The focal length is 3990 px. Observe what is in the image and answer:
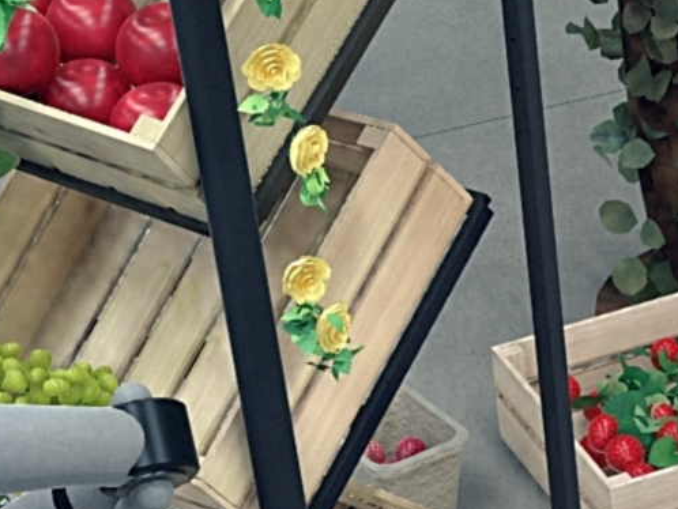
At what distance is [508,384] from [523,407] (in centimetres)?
4.9

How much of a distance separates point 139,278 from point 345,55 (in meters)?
0.482

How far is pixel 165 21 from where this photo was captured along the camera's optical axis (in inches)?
139.42

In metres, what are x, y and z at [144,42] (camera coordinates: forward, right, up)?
(3.533, -0.172, 0.188)

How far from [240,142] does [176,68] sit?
0.432 feet

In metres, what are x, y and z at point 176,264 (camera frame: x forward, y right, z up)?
(3.907, -0.159, -0.010)

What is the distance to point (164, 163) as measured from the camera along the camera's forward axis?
3.409 meters

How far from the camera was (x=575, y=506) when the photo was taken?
3.886m

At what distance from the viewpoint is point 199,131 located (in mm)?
3411

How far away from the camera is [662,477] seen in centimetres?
493.2

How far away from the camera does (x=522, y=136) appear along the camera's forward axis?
367.3cm

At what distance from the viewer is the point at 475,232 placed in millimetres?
3733

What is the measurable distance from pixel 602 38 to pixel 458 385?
518 mm

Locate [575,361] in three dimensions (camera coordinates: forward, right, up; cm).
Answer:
(527.8, 31.2, -14.1)

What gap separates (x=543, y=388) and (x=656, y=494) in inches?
45.43

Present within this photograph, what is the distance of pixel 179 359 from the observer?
383.9 cm

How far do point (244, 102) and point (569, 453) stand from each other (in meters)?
0.677

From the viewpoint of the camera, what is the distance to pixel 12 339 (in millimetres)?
3944
